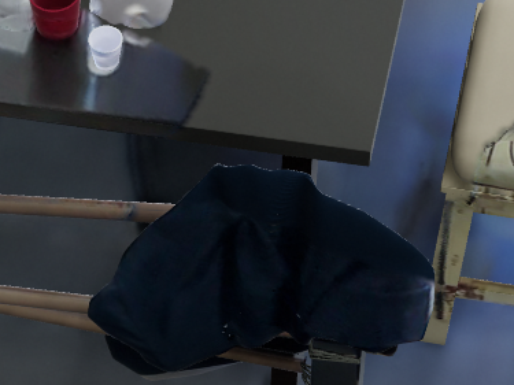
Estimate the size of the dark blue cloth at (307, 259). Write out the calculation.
Actual size ≈ 40.3 cm
Endpoints: (111, 280), (416, 248)
Size in pixels = sqrt((416 - 111)^2 + (280 - 248)^2) = 307 px
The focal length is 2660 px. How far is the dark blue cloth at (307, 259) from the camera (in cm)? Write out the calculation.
Distance from the camera = focal length * actual size / size in pixels = 2660 * 40.3 / 307 = 349.2 cm
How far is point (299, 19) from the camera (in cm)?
378.5
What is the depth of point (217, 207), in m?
3.493
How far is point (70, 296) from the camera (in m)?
3.626
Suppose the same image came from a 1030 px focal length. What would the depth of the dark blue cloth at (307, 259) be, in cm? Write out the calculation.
Distance from the camera = focal length * actual size / size in pixels = 1030 * 40.3 / 307 = 135.2 cm
